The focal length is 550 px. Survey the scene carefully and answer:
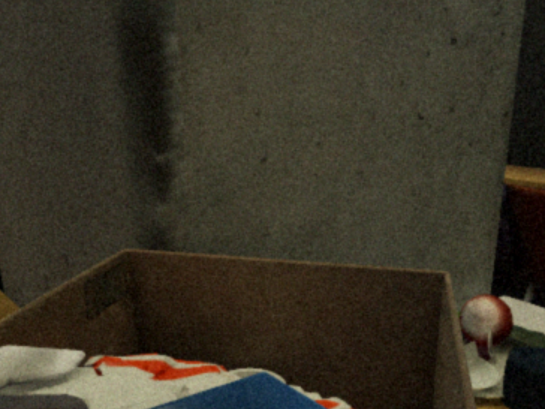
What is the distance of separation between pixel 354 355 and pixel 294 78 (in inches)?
13.46

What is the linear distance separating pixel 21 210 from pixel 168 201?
1.759ft

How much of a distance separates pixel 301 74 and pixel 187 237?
0.814 feet

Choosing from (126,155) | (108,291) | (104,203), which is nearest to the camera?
(108,291)

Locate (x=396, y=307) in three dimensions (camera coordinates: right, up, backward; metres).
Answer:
(0.132, -0.110, -0.572)

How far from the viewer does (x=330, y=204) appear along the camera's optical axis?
0.77m

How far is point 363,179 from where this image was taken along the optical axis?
810mm

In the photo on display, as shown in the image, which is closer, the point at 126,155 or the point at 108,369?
the point at 108,369

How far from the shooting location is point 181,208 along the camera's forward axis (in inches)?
24.70

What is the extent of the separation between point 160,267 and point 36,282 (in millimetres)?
531

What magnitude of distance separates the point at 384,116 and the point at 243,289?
0.36 meters

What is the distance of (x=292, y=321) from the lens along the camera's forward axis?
605 mm

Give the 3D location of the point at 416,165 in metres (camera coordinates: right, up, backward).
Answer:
(0.234, 0.062, -0.889)

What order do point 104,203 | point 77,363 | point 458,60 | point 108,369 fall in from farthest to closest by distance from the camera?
point 458,60 → point 104,203 → point 108,369 → point 77,363

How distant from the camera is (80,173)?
795 millimetres

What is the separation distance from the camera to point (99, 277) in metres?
0.58

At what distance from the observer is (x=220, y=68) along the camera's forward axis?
24.71 inches

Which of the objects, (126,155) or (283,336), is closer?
(283,336)

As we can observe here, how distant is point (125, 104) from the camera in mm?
656

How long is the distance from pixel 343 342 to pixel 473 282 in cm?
58.5

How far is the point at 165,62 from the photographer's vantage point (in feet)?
1.95

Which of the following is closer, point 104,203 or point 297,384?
point 297,384

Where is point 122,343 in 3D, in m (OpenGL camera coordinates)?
(-0.171, -0.159, -0.626)
